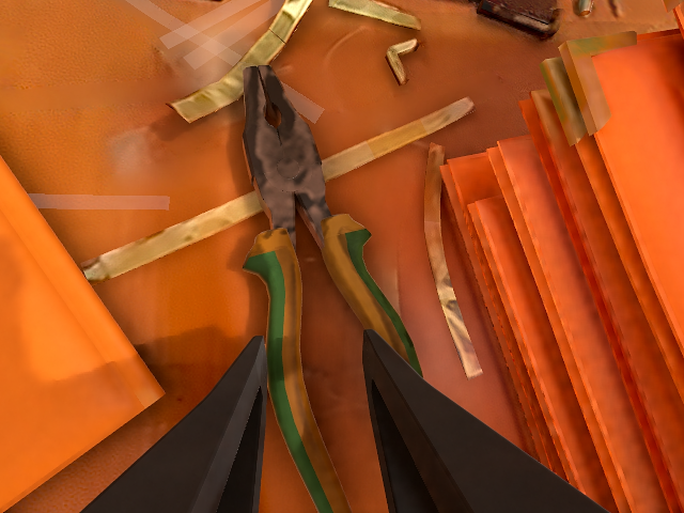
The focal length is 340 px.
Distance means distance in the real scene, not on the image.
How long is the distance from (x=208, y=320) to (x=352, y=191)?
80 millimetres

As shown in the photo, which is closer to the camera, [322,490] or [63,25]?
[322,490]

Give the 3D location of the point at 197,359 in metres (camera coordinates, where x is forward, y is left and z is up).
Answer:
(0.122, 0.054, -0.038)

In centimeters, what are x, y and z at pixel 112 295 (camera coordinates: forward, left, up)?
(11.8, 8.4, -1.4)

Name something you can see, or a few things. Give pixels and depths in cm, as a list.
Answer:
- green handled pliers (284,158): 13.0 cm
- long yellowish strip (113,266): 11.8 cm
- narrow beige strip (466,352): 15.0 cm
- pale yellow strip (383,13): 17.0 cm
- pale yellow strips (210,98): 13.0 cm
- clear plastic strip (223,13): 14.7 cm

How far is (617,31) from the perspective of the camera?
215 mm

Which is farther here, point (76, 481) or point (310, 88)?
point (310, 88)

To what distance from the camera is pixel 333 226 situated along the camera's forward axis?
128 mm

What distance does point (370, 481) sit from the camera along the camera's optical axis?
5.18 inches

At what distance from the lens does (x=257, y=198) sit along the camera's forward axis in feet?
0.447

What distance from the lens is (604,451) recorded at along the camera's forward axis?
0.378ft

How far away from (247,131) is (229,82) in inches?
1.22

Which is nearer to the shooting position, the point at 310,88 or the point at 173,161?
the point at 173,161

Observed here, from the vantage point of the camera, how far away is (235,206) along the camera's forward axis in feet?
0.438

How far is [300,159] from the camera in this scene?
0.132 m

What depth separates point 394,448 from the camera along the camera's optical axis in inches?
3.54

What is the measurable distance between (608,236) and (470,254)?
0.179 feet

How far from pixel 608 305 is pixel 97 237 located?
0.167m
